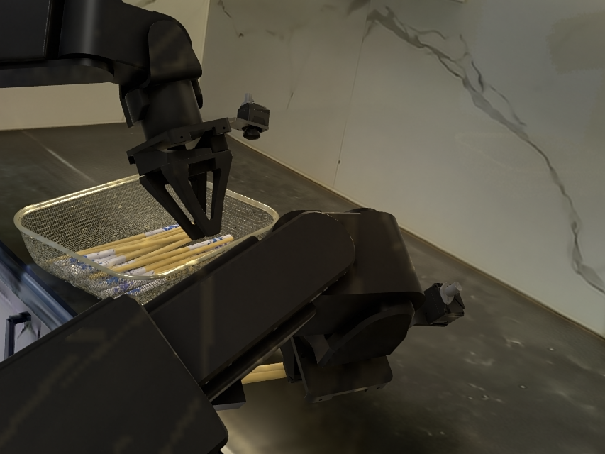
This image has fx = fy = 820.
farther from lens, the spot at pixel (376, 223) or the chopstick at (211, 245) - the chopstick at (211, 245)
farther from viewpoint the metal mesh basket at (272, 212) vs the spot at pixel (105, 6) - the metal mesh basket at (272, 212)
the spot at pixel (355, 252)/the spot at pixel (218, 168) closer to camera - the spot at pixel (355, 252)
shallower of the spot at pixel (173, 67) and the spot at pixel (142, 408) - the spot at pixel (142, 408)
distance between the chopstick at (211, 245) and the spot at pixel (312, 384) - 49.3 cm
